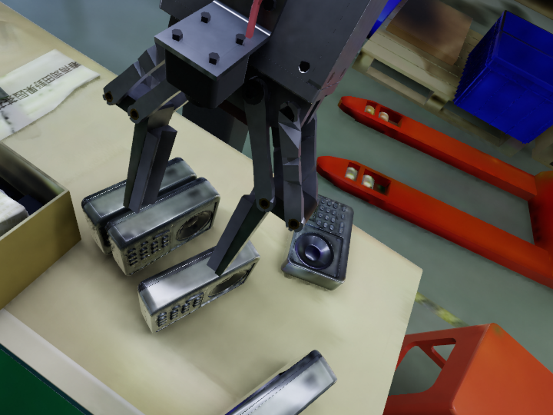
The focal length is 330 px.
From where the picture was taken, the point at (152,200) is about 22.8 cm away.
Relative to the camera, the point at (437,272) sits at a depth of 148.5 cm.
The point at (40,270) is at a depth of 29.0 cm.
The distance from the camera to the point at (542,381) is 78.7 cm.
